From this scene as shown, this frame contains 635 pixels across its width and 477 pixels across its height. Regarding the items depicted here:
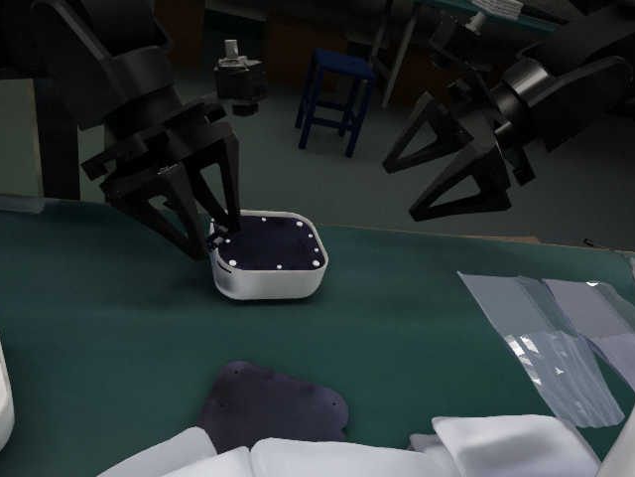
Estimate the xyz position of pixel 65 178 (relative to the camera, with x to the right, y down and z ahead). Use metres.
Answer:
(-0.347, -0.083, 0.663)

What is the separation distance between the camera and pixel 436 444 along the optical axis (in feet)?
1.06

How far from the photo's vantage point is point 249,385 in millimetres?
347

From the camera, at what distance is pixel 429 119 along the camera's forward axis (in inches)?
17.65

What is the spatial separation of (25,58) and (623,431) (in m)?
0.44

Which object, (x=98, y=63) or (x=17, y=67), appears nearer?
(x=98, y=63)

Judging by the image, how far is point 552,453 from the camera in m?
0.32

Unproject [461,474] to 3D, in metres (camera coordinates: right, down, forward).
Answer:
(0.090, 0.147, 0.297)

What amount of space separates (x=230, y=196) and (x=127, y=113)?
0.10m

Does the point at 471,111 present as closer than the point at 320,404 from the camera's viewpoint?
No

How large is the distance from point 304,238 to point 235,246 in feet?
0.23

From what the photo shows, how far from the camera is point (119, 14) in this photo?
0.32m

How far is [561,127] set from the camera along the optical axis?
38.3 cm

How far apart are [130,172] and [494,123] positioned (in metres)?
0.29

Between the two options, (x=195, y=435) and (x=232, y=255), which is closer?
(x=195, y=435)

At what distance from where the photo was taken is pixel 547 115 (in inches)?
14.71

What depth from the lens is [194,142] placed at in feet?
1.14
